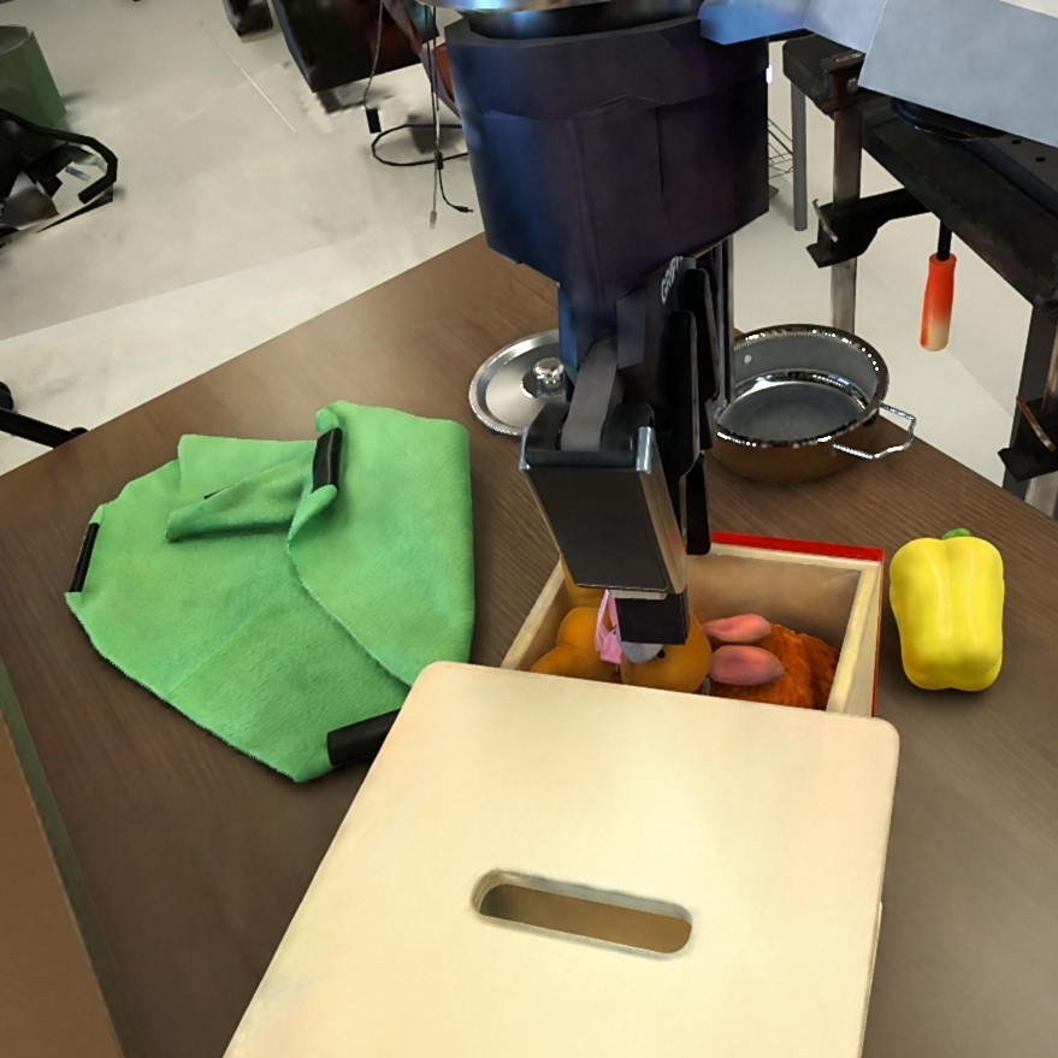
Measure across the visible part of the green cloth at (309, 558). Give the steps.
Real size ≈ 19.8 cm
Edge pixels: (166, 701), (448, 420)
Apparent size = √((448 − 166)² + (701 − 420)²) = 398 px
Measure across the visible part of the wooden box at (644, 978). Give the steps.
Real size ≈ 15.0 cm
Edge pixels: (286, 932), (867, 1008)
Apparent size = √((867 − 286)² + (1008 − 932)²) = 586 px
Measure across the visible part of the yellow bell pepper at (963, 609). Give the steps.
Real size ≈ 4.5 cm
Edge pixels: (893, 609), (1002, 609)
Apparent size = 1002 − 893 = 109 px
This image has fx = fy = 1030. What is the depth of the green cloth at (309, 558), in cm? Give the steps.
Distance from the camera = focal length × real size / apparent size = 1030 × 19.8 / 398 = 51.2 cm
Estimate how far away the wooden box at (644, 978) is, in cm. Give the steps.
Distance from the camera = focal length × real size / apparent size = 1030 × 15.0 / 586 = 26.4 cm
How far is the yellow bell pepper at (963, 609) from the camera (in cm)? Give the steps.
Distance from the camera = focal length × real size / apparent size = 1030 × 4.5 / 109 = 42.5 cm
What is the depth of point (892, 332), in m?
1.761
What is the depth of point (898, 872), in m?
0.378
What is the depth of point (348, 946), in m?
0.269
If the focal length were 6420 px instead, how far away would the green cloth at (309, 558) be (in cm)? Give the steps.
Distance from the camera = focal length × real size / apparent size = 6420 × 19.8 / 398 = 319.4 cm
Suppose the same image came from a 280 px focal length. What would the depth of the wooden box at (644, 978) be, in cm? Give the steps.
Distance from the camera = focal length × real size / apparent size = 280 × 15.0 / 586 = 7.2 cm
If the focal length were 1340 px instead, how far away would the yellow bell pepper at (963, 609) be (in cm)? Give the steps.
Distance from the camera = focal length × real size / apparent size = 1340 × 4.5 / 109 = 55.3 cm
